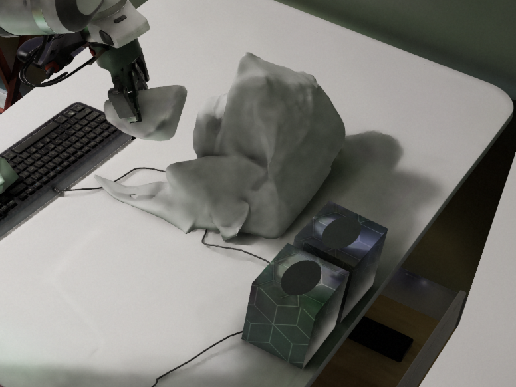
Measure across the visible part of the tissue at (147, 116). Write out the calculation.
Real span: about 8.2 cm
Edges: (144, 90), (150, 140)
Span in pixels = sqrt((150 - 144)^2 + (140 - 90)^2) = 50 px
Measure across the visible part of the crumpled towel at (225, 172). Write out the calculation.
Real span: about 37.3 cm
Edges: (166, 221), (325, 93)
Span in pixels = sqrt((325 - 166)^2 + (221 - 93)^2) = 204 px
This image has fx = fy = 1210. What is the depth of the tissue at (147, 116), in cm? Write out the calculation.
Distance from the camera = focal length * real span / span in pixels = 1210 * 8.2 / 50 = 198.4 cm
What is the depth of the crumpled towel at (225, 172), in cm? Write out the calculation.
Distance from the camera = focal length * real span / span in pixels = 1210 * 37.3 / 204 = 221.2 cm
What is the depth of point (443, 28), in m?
2.511
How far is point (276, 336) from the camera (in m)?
1.878
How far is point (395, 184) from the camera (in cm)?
222.8
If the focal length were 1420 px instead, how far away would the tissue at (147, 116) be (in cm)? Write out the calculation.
Distance from the camera = focal length * real span / span in pixels = 1420 * 8.2 / 50 = 232.9 cm
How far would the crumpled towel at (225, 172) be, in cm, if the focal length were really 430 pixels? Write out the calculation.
Distance from the camera = focal length * real span / span in pixels = 430 * 37.3 / 204 = 78.6 cm
